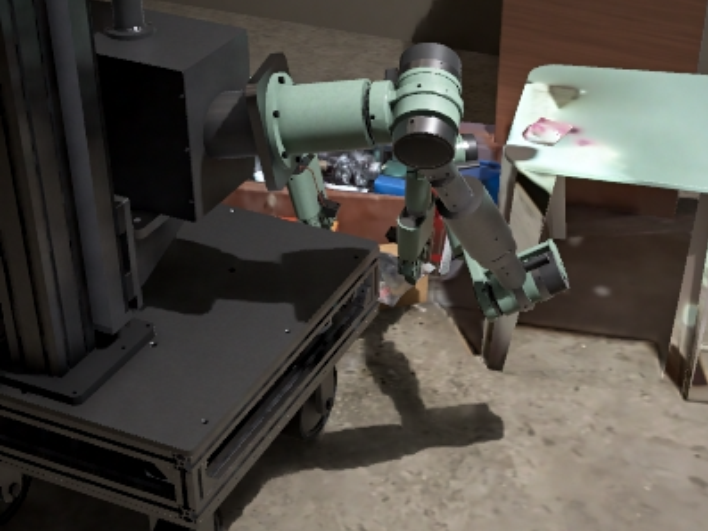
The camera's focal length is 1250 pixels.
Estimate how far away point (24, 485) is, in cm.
198.4
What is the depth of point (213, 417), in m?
1.640
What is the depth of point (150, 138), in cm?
167.1
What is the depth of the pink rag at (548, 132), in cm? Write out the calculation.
Actual span ≈ 6.6 cm
Edges: (526, 127), (563, 137)
Span in pixels = √((563 - 526)² + (137 - 127)²) = 38 px
Distance = focal length × actual span / span in pixels = 1250 × 6.6 / 38 = 217.1 cm
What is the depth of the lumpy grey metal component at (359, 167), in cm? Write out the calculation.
Actual span ≈ 12.0 cm
Edges: (326, 167), (381, 167)
Span in pixels = 381 - 326 = 55 px
Distance = focal length × actual span / span in pixels = 1250 × 12.0 / 55 = 272.7 cm
